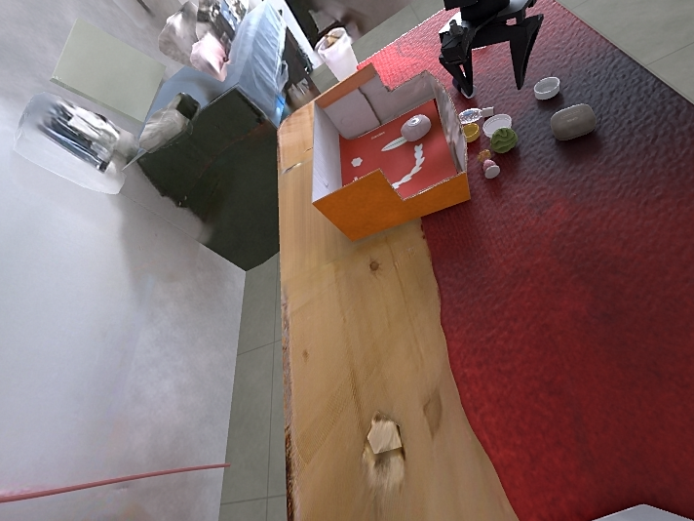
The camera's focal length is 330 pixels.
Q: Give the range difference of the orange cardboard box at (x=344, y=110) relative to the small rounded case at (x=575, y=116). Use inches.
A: approx. 9.2 inches
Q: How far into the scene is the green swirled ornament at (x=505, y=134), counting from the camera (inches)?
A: approx. 19.2 inches
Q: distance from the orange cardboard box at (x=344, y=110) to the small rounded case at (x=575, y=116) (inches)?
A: approx. 16.1 inches
